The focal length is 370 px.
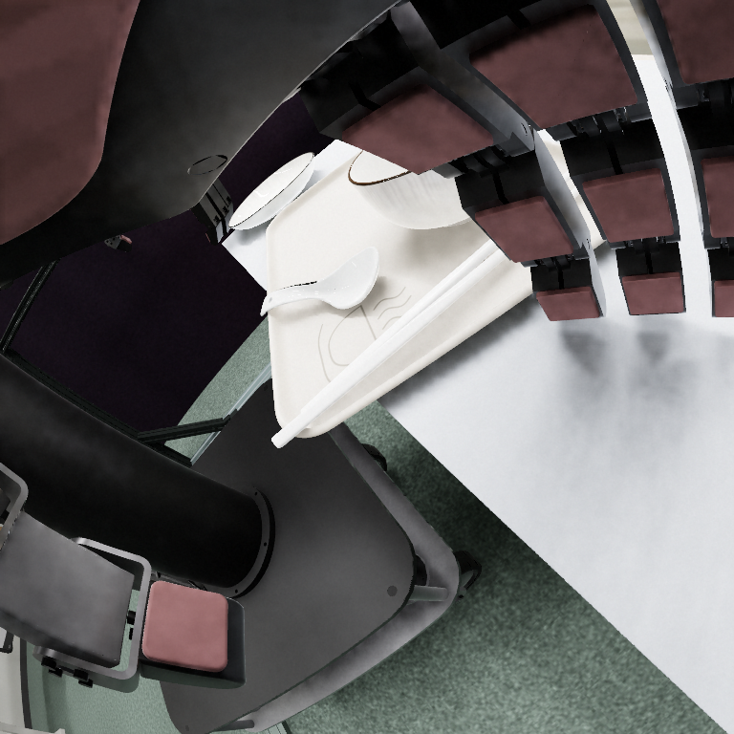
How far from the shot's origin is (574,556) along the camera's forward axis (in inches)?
3.99

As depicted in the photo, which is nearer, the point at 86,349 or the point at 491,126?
the point at 491,126

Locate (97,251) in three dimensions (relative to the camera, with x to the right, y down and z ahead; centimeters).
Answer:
(-119.6, -51.0, 128.2)

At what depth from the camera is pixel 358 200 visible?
362 millimetres

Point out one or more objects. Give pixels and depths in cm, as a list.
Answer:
- white chopstick [280,436]: 19.0 cm
- white plate [296,169]: 57.2 cm
- white soup spoon [355,279]: 26.1 cm

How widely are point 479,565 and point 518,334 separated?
595 mm

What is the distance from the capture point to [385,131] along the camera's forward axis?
66 mm

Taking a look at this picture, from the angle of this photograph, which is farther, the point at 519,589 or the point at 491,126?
the point at 519,589

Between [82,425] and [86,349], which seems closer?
[82,425]

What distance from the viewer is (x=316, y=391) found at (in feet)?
0.746

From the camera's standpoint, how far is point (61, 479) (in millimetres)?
290

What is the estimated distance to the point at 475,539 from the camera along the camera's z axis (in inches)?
28.10

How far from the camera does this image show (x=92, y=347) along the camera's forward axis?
55.91 inches

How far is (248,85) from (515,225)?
97mm

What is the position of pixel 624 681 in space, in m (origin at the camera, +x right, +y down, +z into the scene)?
(0.458, 0.561, 0.370)

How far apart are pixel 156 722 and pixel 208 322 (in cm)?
184.5

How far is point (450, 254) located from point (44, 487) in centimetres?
44.7

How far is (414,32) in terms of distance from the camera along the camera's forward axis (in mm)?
48
